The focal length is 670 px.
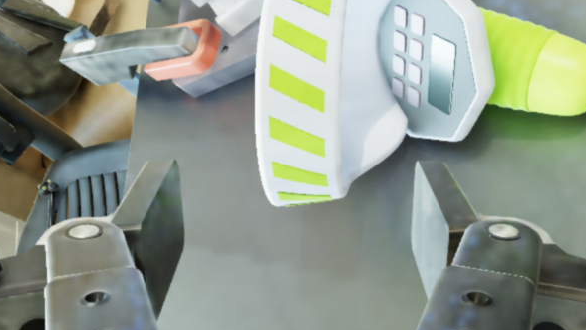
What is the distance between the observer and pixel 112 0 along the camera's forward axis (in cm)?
102.1

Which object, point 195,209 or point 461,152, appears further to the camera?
point 195,209

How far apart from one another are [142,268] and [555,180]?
0.581ft

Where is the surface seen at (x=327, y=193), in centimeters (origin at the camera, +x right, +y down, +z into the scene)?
(1.2, 1.0, 23.2)

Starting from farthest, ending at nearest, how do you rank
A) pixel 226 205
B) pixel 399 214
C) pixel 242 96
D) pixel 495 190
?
1. pixel 242 96
2. pixel 226 205
3. pixel 399 214
4. pixel 495 190

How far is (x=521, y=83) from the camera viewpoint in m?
0.239

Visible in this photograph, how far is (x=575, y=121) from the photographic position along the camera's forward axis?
0.820ft

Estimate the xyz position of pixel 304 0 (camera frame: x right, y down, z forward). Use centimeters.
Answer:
(0.4, -5.2, 21.0)

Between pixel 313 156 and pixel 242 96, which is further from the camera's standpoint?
pixel 242 96

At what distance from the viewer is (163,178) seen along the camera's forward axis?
0.448ft

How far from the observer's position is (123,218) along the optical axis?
11.8cm

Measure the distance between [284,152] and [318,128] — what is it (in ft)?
0.044

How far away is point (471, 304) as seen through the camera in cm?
7.8

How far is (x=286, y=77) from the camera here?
0.204 m

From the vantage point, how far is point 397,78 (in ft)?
0.901

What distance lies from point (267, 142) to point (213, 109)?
16.8cm

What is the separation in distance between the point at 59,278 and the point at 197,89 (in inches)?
11.80
